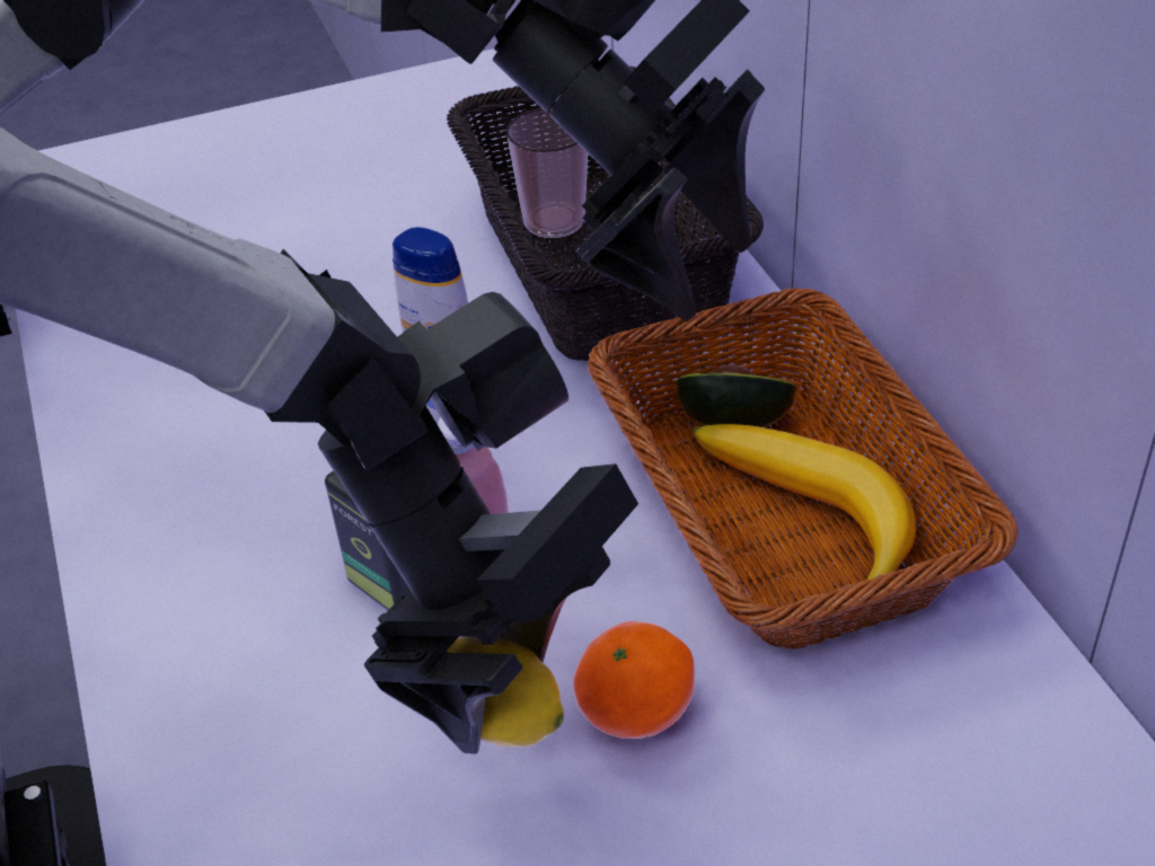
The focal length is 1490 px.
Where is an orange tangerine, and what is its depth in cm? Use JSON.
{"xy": [631, 657], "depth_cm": 87.6}
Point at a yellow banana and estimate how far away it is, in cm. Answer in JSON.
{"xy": [755, 450], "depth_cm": 103.5}
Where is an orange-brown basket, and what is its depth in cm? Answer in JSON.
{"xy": [863, 602], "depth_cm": 89.0}
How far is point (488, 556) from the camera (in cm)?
76.4
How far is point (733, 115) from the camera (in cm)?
94.4
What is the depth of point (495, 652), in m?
0.823
